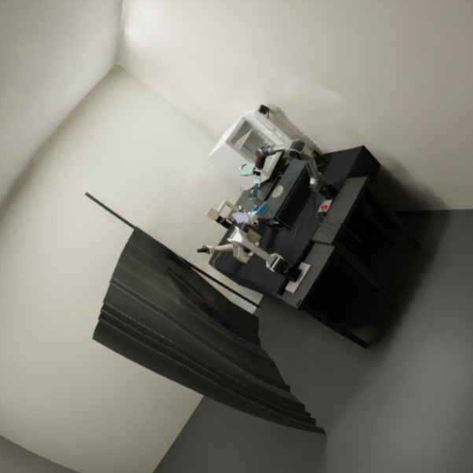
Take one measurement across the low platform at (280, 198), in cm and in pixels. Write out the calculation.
Actual span: about 51.6 cm
Endpoints: (272, 228), (290, 163)
Apparent span = sqrt((290 - 272)^2 + (228 - 163)^2) = 67 px
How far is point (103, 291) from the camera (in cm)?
241.9
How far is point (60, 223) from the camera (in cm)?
228.8
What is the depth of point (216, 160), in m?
2.33
